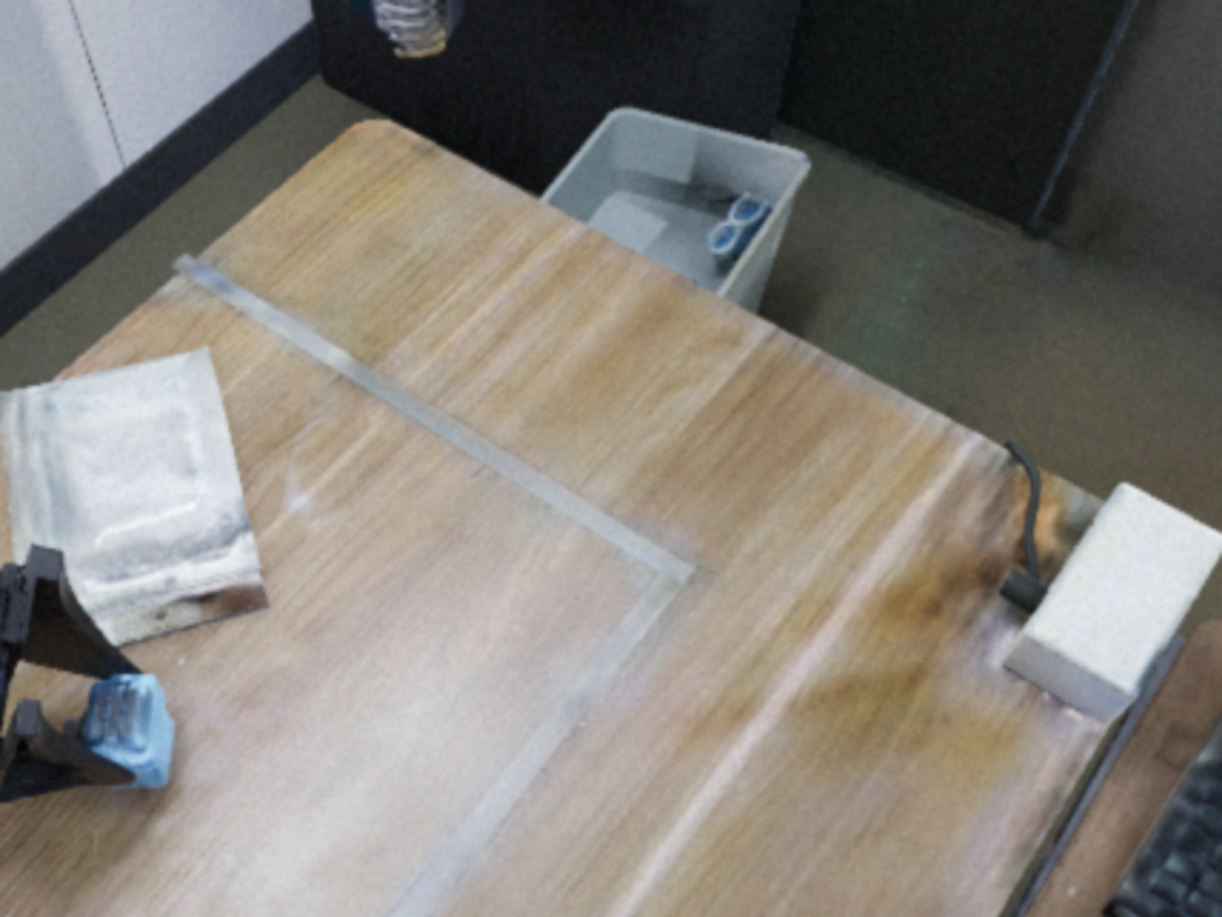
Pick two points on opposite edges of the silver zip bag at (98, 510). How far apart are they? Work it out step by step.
True size ≈ 15.5 cm
Edges: (11, 531), (239, 478)
Apparent size = √((239 − 11)² + (531 − 478)²) = 234 px
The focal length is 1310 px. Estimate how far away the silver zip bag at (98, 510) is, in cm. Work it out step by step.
Depth = focal length × true size / apparent size = 1310 × 15.5 / 234 = 86.8 cm
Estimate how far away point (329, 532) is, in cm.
88.0
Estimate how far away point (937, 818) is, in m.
0.78
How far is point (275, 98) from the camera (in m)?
2.35
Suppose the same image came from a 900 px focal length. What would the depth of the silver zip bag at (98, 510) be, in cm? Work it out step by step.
Depth = focal length × true size / apparent size = 900 × 15.5 / 234 = 59.6 cm
